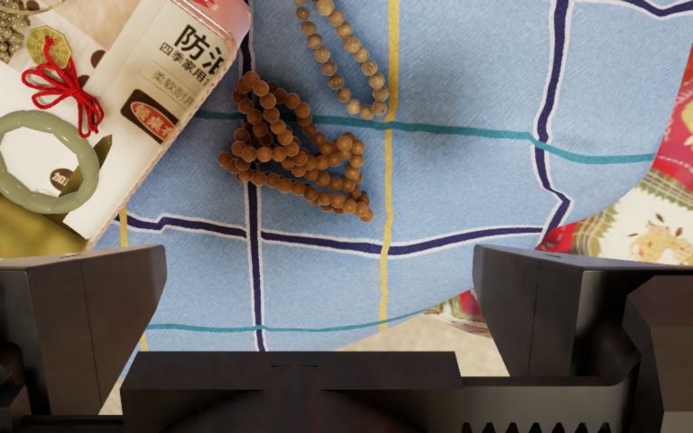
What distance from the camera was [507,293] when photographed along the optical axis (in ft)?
0.584

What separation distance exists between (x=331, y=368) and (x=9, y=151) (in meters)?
0.394

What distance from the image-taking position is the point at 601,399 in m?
0.125

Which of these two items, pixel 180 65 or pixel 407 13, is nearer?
pixel 407 13

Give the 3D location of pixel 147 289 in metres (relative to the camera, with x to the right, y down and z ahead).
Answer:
(-0.052, 0.019, 0.194)

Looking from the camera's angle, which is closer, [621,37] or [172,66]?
[621,37]

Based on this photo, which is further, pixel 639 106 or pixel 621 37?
pixel 639 106

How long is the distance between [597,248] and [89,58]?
322 mm

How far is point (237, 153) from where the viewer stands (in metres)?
0.405

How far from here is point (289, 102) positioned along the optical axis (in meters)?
0.401

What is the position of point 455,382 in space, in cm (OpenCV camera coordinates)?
(1.5, 2.3, 10.6)

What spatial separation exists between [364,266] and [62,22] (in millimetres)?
219

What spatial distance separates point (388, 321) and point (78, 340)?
1.217 feet

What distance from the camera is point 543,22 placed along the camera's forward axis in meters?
0.367

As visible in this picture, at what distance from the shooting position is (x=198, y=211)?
457mm

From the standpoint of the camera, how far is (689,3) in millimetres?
367

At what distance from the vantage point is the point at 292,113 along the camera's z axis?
0.414m
